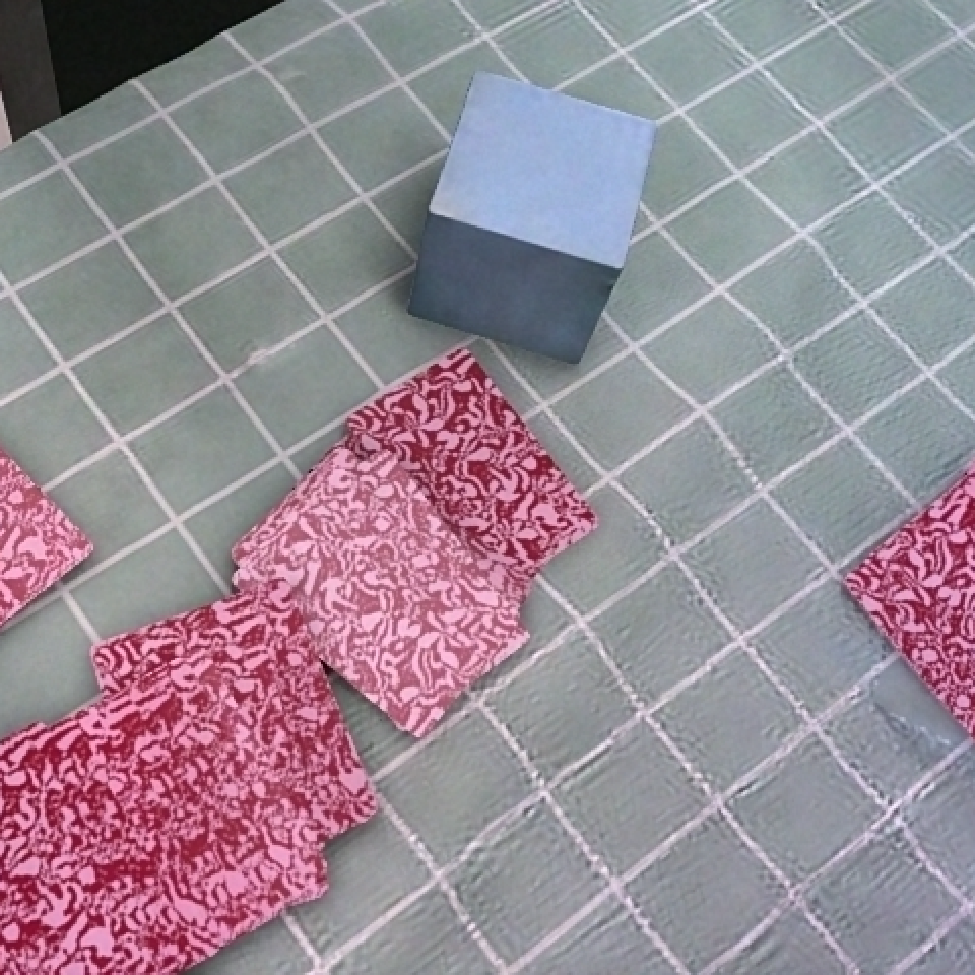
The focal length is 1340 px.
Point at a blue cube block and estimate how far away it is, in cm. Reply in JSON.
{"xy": [516, 179], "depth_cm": 47.4}
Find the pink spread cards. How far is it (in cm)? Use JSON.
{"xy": [267, 697], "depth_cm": 45.3}
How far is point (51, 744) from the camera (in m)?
0.440
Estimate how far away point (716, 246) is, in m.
0.555
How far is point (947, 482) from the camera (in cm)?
52.2
